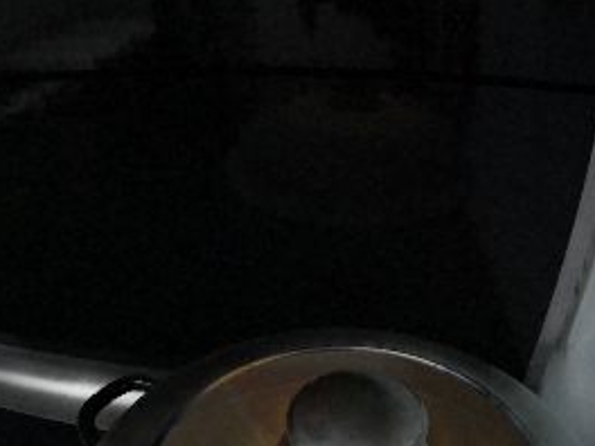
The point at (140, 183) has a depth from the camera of 364 millimeters.
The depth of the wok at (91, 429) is 277 millimeters.
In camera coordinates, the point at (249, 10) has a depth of 297 millimeters.
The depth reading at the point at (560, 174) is 330 millimeters.
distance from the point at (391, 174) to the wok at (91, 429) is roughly 246 millimeters
